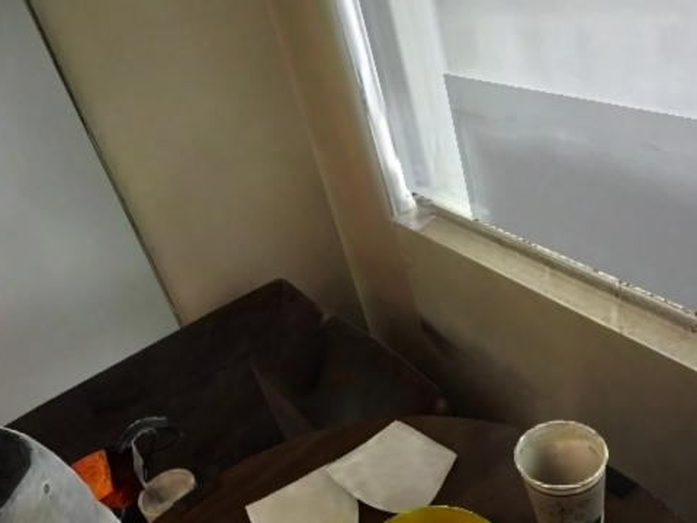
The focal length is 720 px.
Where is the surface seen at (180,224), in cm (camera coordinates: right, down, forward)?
(-47.7, -10.5, 205.9)

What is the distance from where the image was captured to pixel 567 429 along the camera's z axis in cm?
75.0

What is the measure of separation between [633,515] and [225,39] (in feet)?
5.24

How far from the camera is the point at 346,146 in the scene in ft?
6.47

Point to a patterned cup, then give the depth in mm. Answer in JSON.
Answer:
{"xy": [567, 462], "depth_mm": 770}

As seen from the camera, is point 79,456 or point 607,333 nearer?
point 607,333

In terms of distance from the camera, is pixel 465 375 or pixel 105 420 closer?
pixel 105 420

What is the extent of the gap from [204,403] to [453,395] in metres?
0.75

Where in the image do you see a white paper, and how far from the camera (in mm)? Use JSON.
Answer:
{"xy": [373, 478], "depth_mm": 907}

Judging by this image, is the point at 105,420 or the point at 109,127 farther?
the point at 109,127

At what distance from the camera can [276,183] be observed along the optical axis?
7.120ft

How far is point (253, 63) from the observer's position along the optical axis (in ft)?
6.61

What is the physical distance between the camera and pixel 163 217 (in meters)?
2.03

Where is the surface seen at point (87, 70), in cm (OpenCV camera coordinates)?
(-65.1, -47.7, 180.4)

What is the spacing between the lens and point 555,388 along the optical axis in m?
1.62

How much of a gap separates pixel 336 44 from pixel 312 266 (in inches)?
31.52

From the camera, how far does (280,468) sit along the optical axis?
3.196 feet

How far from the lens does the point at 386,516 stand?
33.83 inches

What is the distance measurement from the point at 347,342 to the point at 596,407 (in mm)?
567
